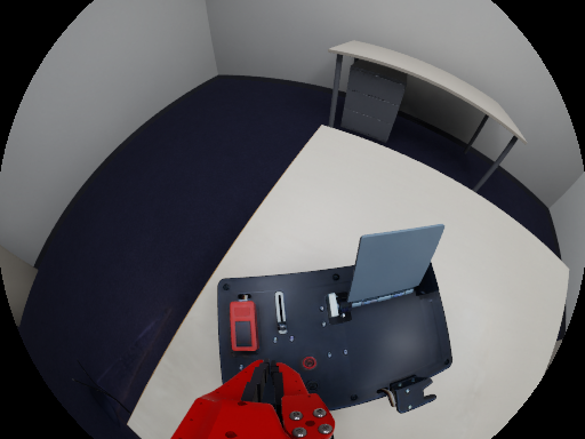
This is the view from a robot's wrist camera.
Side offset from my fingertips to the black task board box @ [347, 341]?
Probably 2.2 in right.
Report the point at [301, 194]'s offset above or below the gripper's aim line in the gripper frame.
Jog 7.0 in up.
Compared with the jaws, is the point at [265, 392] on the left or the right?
It's left for the point at [265, 392].
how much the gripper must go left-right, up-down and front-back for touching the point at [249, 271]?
About 2.5 in left, 1.9 in up and 6.1 in forward.
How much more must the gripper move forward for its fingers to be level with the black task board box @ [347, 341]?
That'd be 1.6 in.
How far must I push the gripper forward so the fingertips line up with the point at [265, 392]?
Roughly 0.7 in.
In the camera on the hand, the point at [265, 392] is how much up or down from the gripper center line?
2.1 in down in the wrist view.
